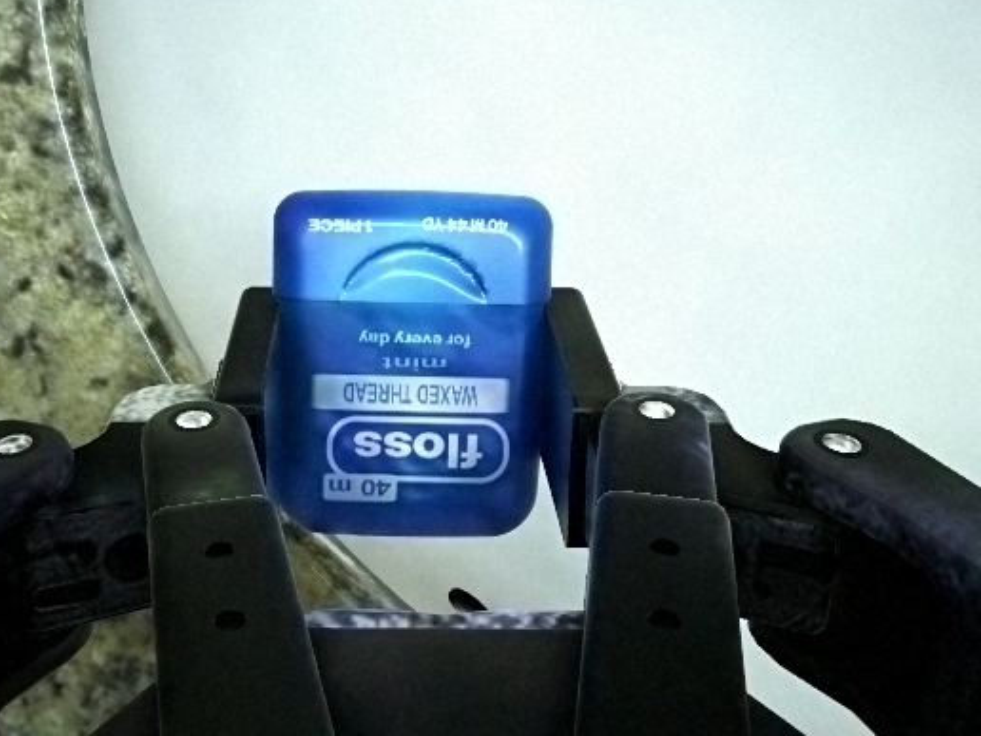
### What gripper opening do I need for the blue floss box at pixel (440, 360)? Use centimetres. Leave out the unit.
3.7

